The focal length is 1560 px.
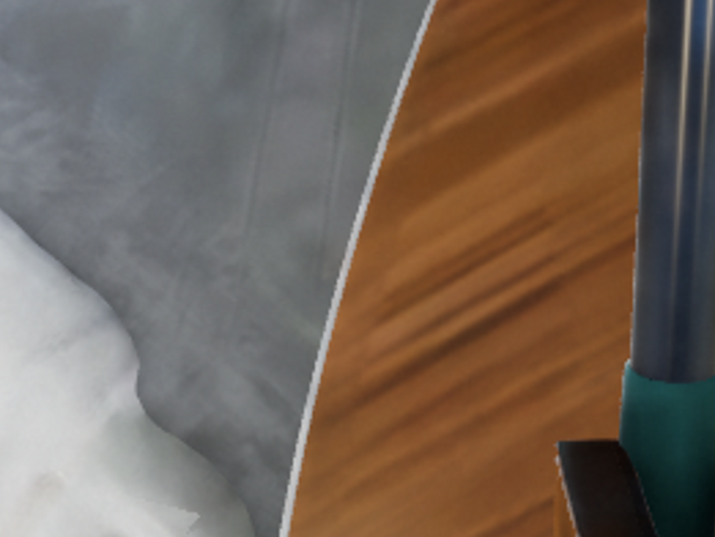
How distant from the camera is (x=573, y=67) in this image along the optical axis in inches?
9.91

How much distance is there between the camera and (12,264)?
2.349 ft

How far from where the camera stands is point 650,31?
0.15 m

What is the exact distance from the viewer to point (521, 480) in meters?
0.27

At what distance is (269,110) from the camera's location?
0.72 metres

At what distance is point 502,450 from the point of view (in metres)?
0.27

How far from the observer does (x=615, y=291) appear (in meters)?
0.26

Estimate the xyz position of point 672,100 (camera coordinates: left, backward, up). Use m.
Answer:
(-0.030, -0.148, 0.016)

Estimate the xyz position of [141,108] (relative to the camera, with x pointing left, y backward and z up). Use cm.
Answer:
(9.9, -71.7, 7.3)

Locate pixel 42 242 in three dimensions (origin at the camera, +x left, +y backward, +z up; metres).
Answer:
(0.146, -0.728, 0.012)

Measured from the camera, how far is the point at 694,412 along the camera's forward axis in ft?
0.51

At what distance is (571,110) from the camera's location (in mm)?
254
